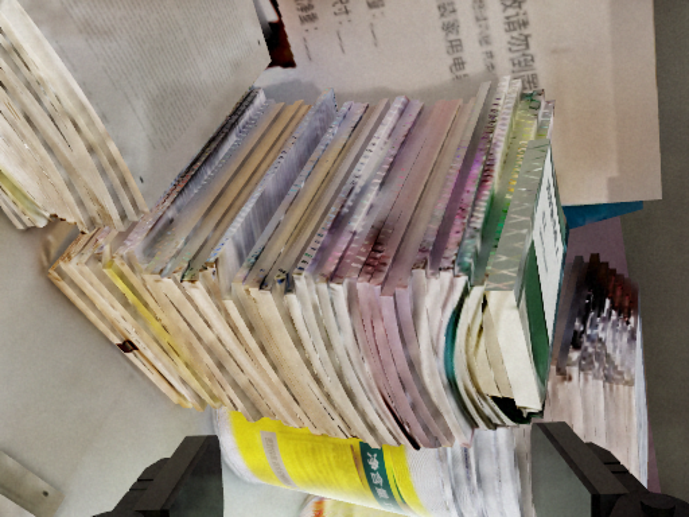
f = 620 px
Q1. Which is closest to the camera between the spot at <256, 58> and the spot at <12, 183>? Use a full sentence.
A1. In the comparison between the spot at <256, 58> and the spot at <12, 183>, the closer to the camera is the spot at <12, 183>.

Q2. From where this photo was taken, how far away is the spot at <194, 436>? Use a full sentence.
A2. The spot at <194, 436> lies at roughly 14.1 cm from the camera.

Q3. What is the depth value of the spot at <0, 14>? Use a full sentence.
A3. Seen from the camera, the spot at <0, 14> lies at a depth of 39.8 cm.

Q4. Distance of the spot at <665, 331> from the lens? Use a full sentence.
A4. The camera is separated from the spot at <665, 331> by 161.7 cm.

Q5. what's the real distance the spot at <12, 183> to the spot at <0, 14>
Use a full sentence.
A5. The 3D distance between the spot at <12, 183> and the spot at <0, 14> comes to 17.7 cm.

